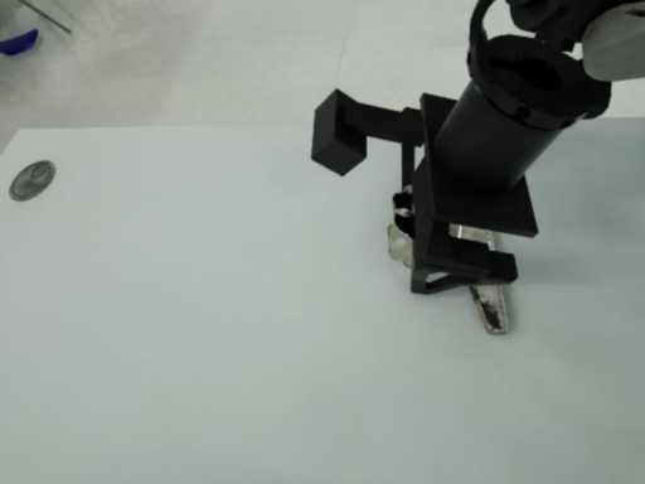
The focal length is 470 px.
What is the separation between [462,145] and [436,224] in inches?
1.89

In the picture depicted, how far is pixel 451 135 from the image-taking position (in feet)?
0.885

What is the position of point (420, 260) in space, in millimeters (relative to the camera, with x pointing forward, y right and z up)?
(277, 58, -11)

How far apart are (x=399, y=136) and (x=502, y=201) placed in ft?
0.241

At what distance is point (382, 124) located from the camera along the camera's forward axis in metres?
0.269

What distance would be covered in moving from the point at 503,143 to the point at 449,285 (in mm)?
116

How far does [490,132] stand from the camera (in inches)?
9.69

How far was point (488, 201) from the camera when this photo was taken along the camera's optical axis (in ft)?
0.909

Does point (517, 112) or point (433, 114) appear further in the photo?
point (433, 114)

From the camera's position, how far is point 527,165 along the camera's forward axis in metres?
0.263

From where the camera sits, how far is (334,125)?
0.862 feet

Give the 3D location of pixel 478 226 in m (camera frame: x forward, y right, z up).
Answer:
(0.270, 0.090, 0.009)

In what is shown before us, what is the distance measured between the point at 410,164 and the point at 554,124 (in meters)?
0.148

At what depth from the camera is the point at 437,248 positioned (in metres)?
0.272

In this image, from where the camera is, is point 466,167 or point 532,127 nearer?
point 532,127

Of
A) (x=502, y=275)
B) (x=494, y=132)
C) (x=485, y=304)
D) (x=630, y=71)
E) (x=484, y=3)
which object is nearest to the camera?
(x=630, y=71)

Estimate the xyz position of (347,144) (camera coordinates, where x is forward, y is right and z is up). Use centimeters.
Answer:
(26.2, 1.4, 5.5)

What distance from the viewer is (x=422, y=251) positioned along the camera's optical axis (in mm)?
274

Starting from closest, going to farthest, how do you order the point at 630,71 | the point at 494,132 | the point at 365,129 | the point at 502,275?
the point at 630,71 < the point at 494,132 < the point at 365,129 < the point at 502,275

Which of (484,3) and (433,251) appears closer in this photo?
(484,3)

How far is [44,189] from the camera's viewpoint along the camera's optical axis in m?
0.562

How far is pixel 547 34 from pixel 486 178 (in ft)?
0.295

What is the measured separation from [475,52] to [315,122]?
0.327 feet
